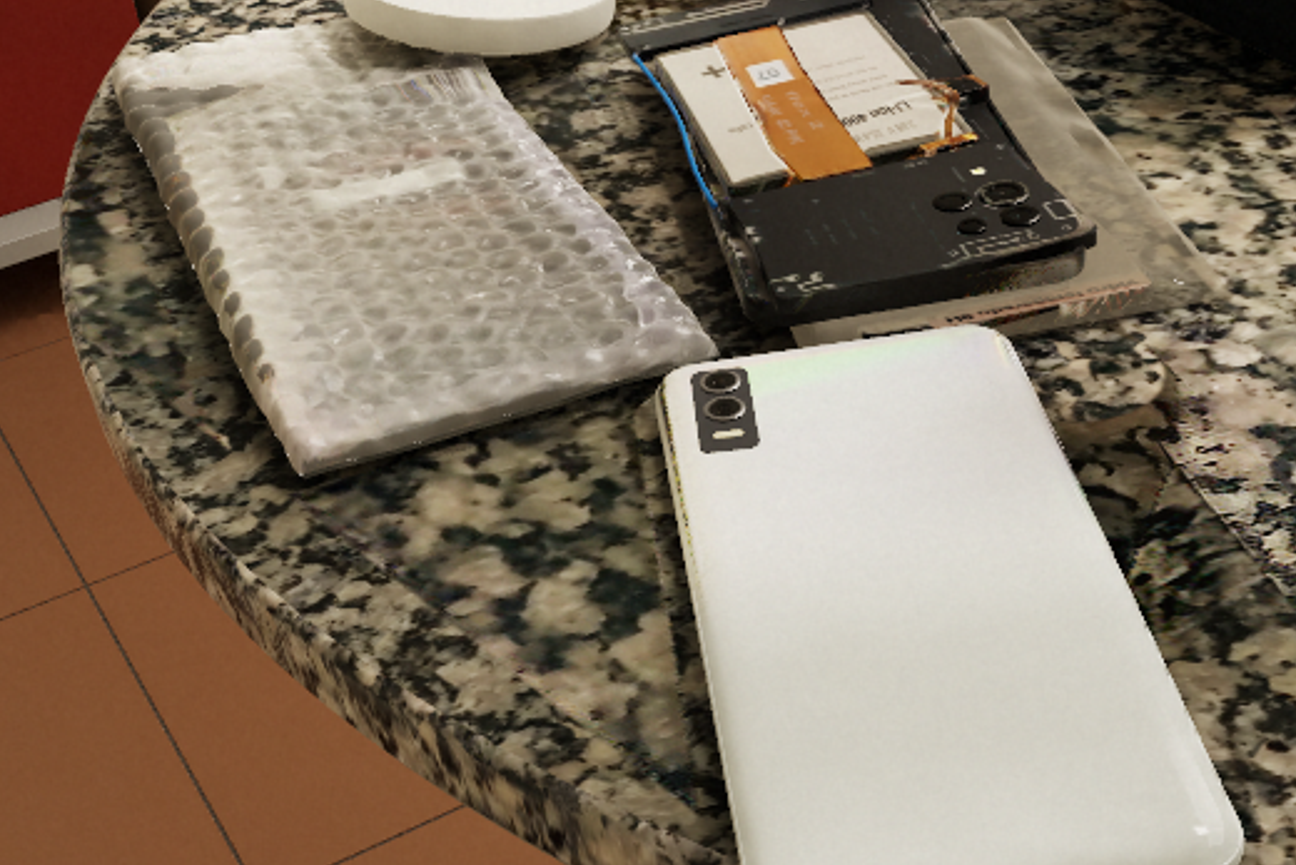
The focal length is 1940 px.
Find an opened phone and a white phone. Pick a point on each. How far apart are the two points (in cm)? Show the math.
Opened phone: at (881, 163), depth ≈ 45.4 cm
White phone: at (868, 499), depth ≈ 35.8 cm
Difference in the image plane ≈ 8.5 cm
Depth difference = 45.4 − 35.8 = 9.6 cm
Distance = √(difference in the image plane² + depth difference²) = √(8.5² + 9.6²) = 12.8 cm
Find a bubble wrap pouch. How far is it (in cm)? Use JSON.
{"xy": [325, 220], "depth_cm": 46.5}
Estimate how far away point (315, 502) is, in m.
0.394
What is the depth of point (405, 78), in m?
0.527
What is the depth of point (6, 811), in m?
1.446
